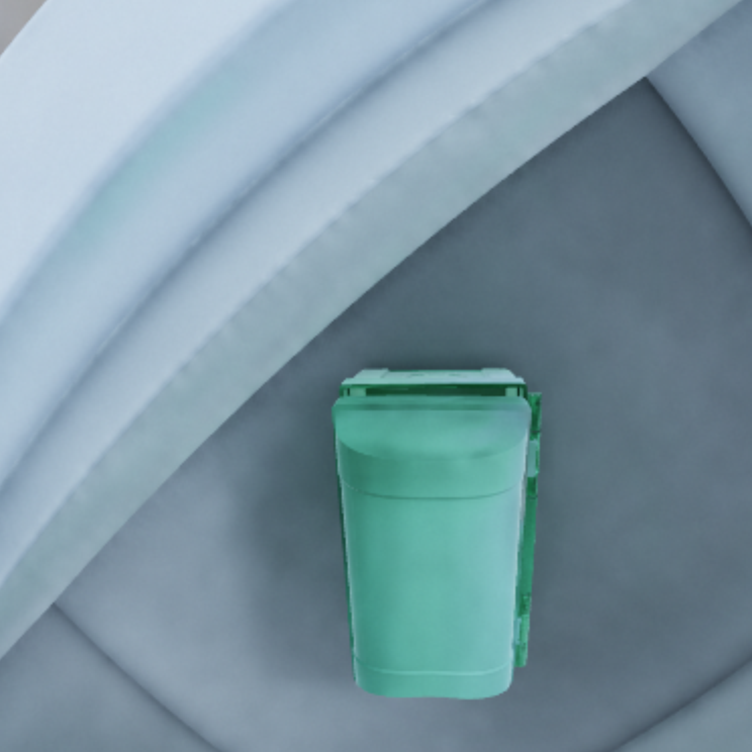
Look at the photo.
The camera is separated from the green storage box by 8.2 inches.
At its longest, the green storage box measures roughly 5.3 inches.
